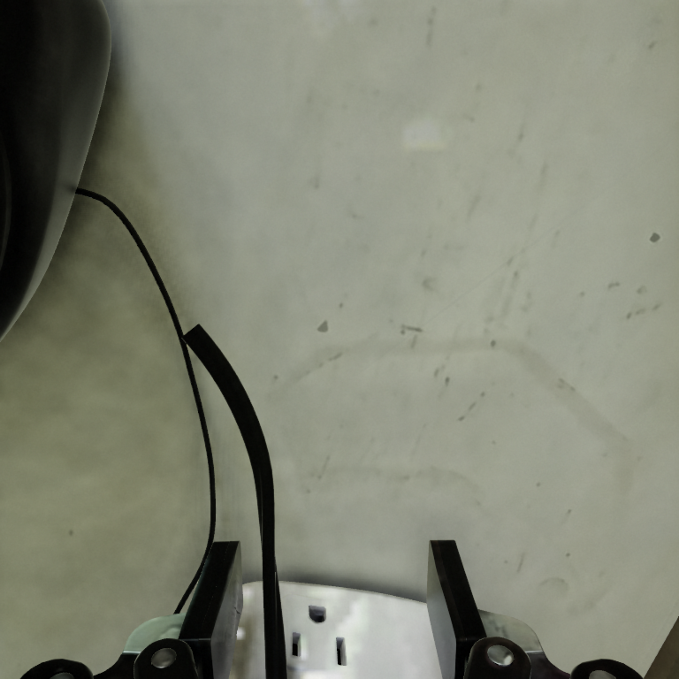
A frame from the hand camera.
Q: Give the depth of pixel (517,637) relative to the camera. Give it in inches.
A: Approximately 5.2 in.
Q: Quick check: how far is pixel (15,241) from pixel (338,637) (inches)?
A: roughly 5.4 in
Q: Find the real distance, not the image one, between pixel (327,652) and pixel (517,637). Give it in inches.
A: My estimate is 2.4 in.
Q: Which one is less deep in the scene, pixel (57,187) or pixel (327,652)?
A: It looks like pixel (57,187) is nearer.
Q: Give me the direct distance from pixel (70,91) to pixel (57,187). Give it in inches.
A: Roughly 0.7 in in a straight line.
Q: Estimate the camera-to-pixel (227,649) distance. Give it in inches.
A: It's about 5.6 in away.
